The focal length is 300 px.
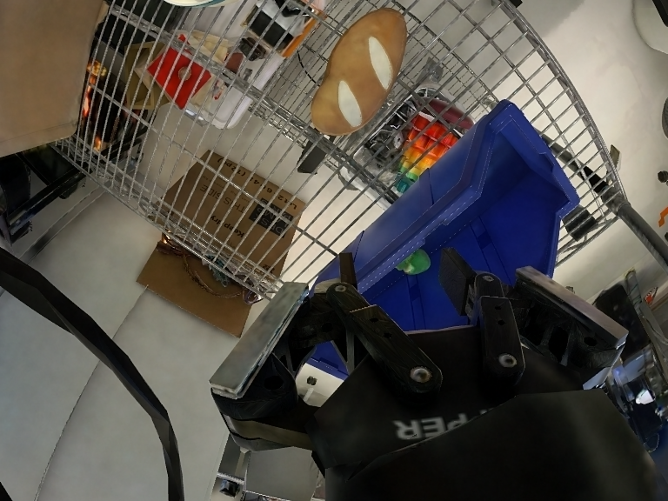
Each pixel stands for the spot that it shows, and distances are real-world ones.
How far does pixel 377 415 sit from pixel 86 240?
4.016 ft

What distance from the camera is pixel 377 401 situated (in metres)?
0.071

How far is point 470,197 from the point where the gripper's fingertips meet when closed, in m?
0.083

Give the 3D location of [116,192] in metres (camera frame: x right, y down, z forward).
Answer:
(-0.935, -0.248, 1.056)

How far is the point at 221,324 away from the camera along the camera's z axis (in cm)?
105.2

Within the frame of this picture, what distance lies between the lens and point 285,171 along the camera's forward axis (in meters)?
1.136

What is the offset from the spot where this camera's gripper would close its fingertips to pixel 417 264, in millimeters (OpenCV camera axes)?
(69, 10, 199)

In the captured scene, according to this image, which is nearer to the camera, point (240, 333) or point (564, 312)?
point (564, 312)

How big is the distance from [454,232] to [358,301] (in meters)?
0.302

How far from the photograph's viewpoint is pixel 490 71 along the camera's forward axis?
2.585 feet

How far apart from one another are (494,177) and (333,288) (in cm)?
29.0

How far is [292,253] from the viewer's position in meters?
1.392

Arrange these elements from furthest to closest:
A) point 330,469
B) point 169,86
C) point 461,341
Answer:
1. point 169,86
2. point 461,341
3. point 330,469

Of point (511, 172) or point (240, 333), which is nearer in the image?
point (511, 172)

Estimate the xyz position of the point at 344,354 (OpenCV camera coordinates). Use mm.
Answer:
(4, 42, 117)

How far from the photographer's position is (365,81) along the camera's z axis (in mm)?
234

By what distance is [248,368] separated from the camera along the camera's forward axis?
77mm

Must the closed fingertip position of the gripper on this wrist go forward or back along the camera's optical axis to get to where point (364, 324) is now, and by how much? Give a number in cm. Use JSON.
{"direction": "back", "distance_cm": 7.8}

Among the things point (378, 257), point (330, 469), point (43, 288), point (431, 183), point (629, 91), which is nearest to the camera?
point (43, 288)

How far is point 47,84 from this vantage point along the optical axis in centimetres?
23.3

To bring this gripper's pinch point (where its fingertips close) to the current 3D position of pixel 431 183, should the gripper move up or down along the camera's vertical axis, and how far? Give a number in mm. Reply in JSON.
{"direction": "up", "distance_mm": 74}

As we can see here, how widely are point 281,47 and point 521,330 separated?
0.666 meters

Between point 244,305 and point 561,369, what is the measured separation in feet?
3.746

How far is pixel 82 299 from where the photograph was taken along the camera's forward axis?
29.68 inches

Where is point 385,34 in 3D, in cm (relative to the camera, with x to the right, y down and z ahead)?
(4.4, -18.4, 21.1)

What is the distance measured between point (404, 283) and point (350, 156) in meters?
0.194

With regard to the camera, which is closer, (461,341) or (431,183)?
(461,341)
